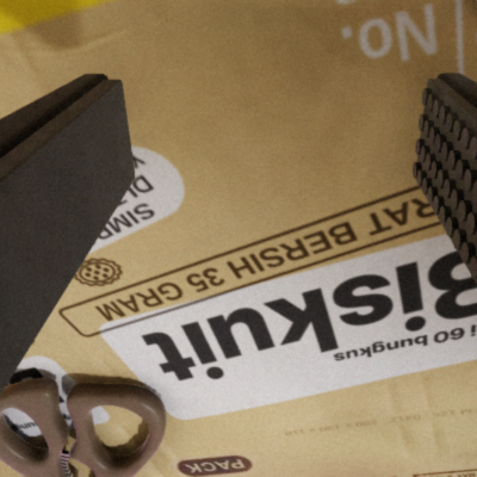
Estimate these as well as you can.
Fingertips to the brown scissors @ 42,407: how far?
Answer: 17.6 cm.
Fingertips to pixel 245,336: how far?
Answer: 11.2 cm.
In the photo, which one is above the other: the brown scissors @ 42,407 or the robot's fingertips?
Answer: The robot's fingertips.
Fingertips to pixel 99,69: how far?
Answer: 5.6 cm.
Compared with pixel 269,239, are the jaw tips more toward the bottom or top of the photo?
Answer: Top.
